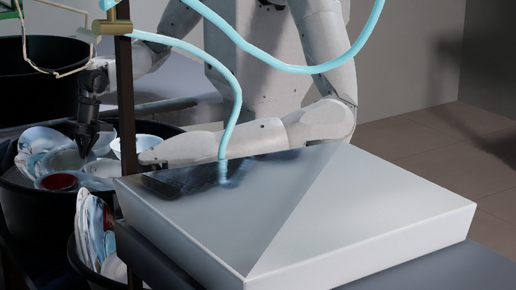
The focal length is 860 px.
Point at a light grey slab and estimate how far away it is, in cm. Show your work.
Position in the image: (295, 214)
Endpoints: (154, 244), (458, 195)
Apparent span = sqrt((458 - 154)^2 + (244 - 195)^2) = 308 px
True span ≈ 47.8 cm
Depth = focal length * true span / apparent span = 860 * 47.8 / 308 = 133.5 cm
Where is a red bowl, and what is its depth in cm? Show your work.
Position in the image: (56, 184)
Endpoints: (40, 184), (76, 178)
Apparent span = sqrt((76 - 40)^2 + (184 - 178)^2) = 36 px
True span ≈ 9.4 cm
Depth = focal length * true span / apparent span = 860 * 9.4 / 36 = 224.6 cm
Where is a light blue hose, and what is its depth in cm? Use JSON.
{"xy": [238, 92], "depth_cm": 151.8}
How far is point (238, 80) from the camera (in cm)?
230.5
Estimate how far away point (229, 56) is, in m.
2.31
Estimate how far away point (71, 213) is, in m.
2.14
